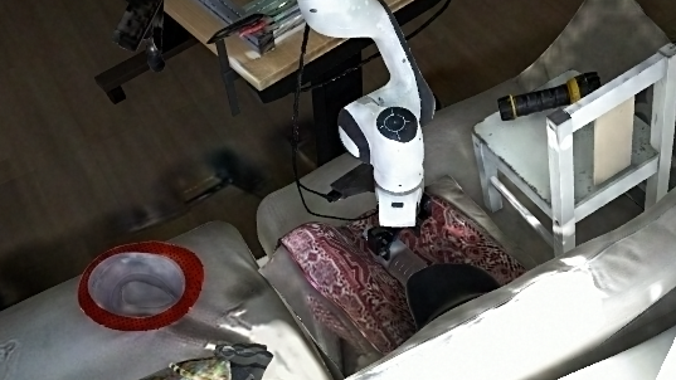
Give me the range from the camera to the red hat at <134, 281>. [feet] 5.7 feet
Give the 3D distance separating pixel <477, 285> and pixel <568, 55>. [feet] 2.5 feet
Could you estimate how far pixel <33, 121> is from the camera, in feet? 9.3 feet
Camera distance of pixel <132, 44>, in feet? 4.3 feet
